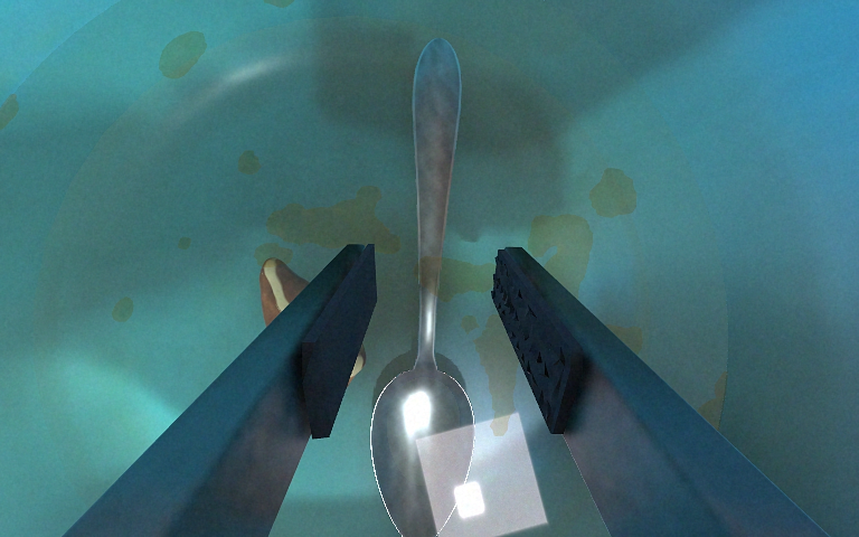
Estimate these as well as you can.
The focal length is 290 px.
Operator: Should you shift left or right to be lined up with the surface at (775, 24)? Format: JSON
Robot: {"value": "right"}
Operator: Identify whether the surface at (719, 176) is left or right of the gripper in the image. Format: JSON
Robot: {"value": "right"}
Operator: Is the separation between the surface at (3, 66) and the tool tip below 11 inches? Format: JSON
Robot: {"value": true}
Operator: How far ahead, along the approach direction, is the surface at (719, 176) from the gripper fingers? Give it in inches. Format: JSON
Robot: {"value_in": 0.6}
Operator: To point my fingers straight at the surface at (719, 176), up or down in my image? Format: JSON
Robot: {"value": "up"}
